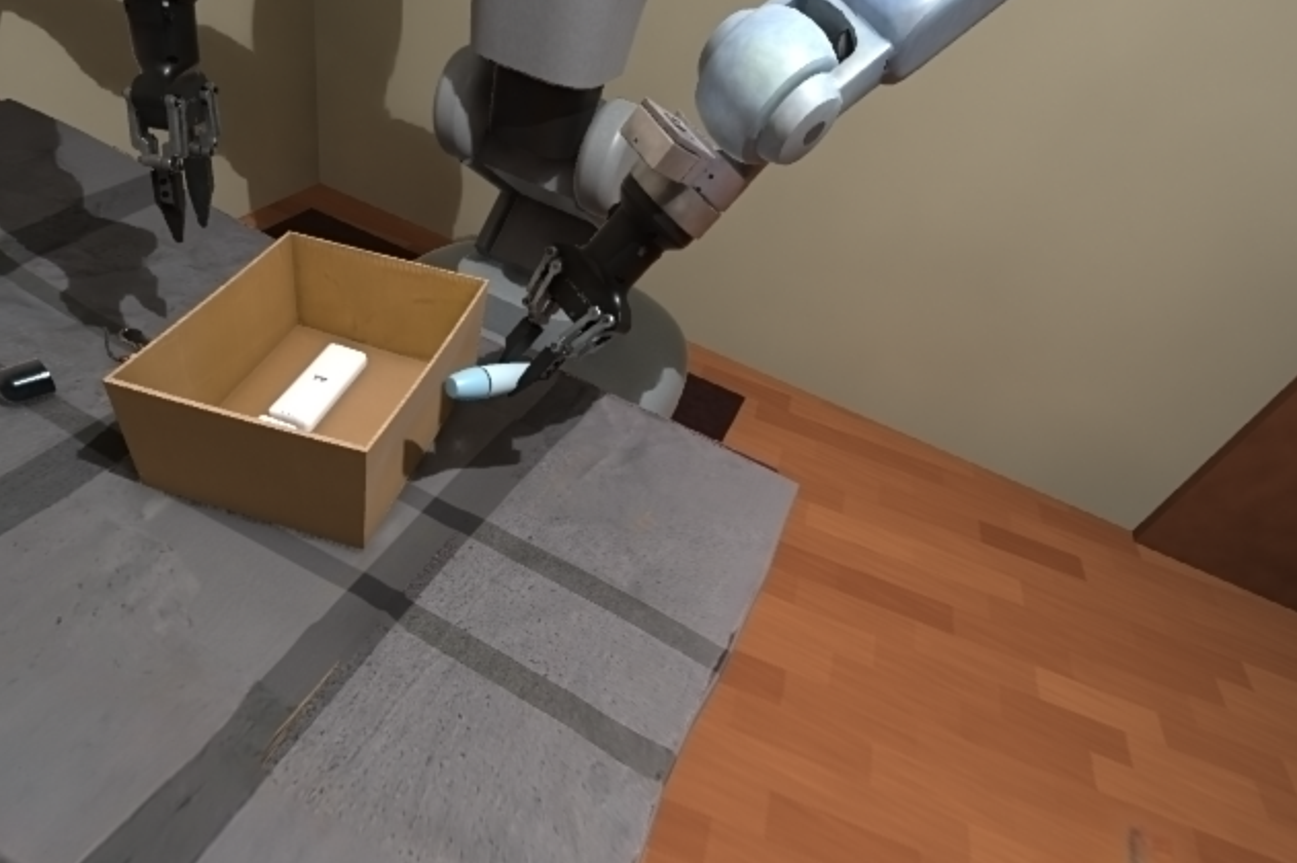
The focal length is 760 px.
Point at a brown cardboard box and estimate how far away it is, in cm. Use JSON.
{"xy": [311, 284], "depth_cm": 84.1}
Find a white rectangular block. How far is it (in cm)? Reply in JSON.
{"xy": [313, 399], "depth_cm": 77.0}
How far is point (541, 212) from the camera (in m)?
1.230
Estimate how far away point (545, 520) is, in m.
0.746
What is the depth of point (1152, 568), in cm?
166.4
